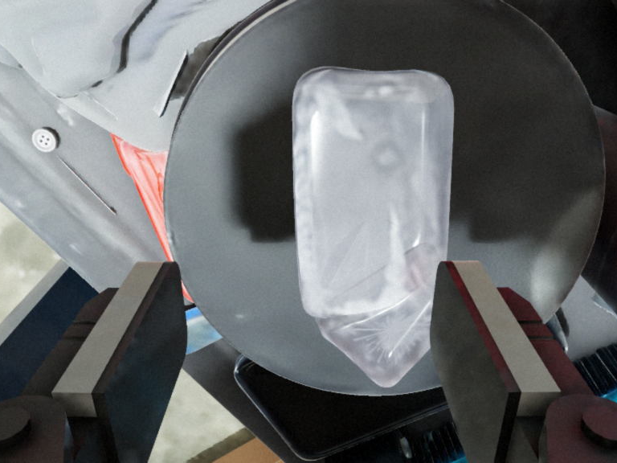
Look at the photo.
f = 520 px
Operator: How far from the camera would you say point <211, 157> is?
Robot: 0.128 m.
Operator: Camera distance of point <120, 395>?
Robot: 0.071 m.
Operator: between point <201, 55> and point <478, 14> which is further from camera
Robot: Point <201, 55>.
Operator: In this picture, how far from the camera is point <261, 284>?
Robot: 0.143 m.
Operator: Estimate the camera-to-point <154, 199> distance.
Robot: 0.247 m.
